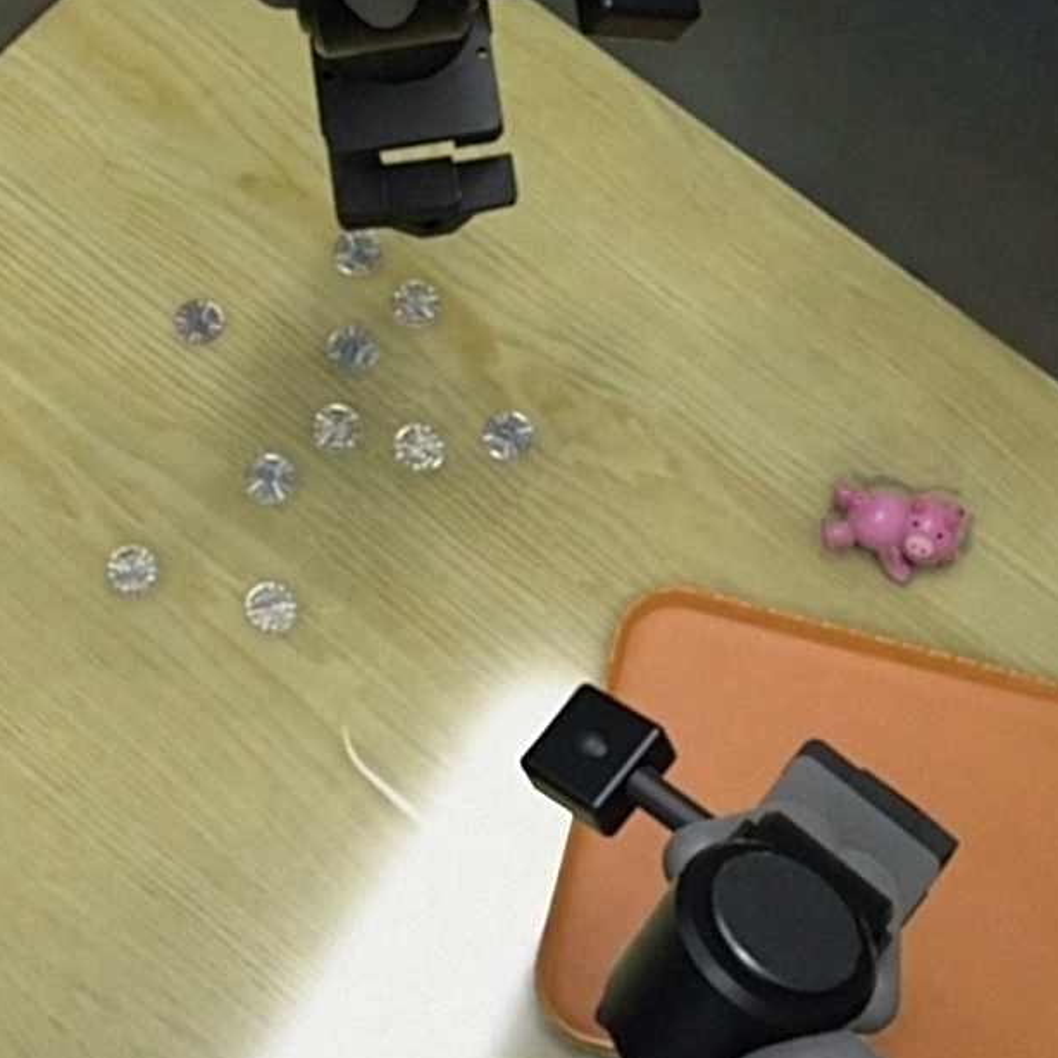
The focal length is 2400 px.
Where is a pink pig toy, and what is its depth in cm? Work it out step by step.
Location: (877, 522)
Endpoints: (820, 520), (954, 546)
Span in pixels = sqrt((954 - 820)^2 + (546 - 520)^2) = 136 px
Actual span: about 6.4 cm
Distance = focal length * actual span / span in pixels = 2400 * 6.4 / 136 = 112.9 cm
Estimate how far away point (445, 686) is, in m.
1.130
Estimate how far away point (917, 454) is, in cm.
119.1
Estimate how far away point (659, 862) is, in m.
1.096
